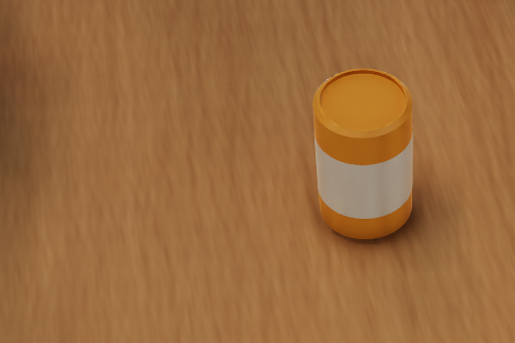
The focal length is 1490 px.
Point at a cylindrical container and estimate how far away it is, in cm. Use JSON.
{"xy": [359, 156], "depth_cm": 62.2}
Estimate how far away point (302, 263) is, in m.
0.656
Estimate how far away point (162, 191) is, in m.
0.681
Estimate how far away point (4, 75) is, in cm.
72.7
